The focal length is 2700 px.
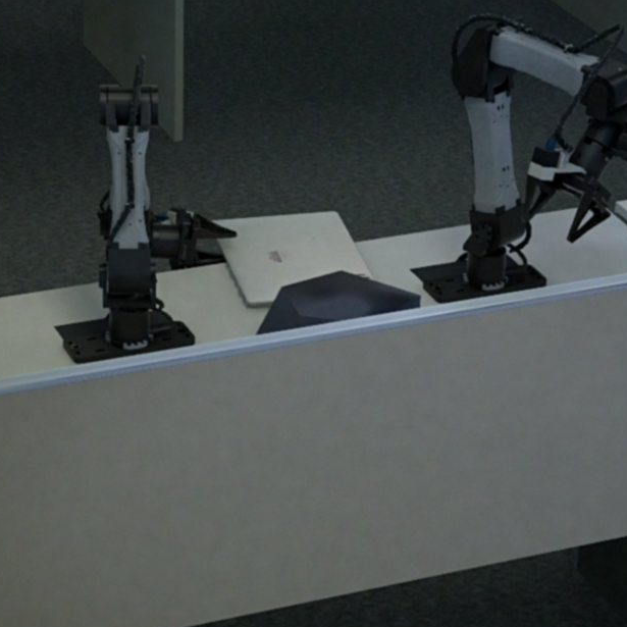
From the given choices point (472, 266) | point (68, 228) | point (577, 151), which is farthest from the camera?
point (68, 228)

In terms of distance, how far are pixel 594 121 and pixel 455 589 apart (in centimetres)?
118.9

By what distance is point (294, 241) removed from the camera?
4.543 metres

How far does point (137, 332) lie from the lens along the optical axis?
13.704ft

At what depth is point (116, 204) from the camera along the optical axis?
417.2 centimetres

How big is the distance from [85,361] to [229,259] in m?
0.415

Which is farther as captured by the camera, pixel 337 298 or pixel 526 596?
pixel 526 596

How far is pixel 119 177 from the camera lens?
417.7 cm

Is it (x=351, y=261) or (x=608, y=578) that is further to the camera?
(x=608, y=578)

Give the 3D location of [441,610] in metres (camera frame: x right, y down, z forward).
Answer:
(0.235, 0.543, 4.939)

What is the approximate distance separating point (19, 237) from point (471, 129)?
2.218 meters

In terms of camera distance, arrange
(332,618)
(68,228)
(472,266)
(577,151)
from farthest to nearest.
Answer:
(68,228)
(332,618)
(472,266)
(577,151)

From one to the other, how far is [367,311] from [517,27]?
0.512 meters

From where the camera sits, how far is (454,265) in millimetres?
4506

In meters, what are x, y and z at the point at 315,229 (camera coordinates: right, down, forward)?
(0.003, -0.142, 4.585)

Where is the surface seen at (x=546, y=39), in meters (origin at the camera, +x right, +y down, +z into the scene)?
(0.361, -0.424, 4.172)

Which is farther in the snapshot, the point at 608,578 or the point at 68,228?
the point at 68,228

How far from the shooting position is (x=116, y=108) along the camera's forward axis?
418.5 cm

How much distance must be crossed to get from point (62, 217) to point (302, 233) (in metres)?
1.949

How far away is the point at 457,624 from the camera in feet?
16.068

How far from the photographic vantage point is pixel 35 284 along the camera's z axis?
6.099m

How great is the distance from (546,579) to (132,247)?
1.283 meters

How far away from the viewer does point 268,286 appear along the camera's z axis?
438.3 cm
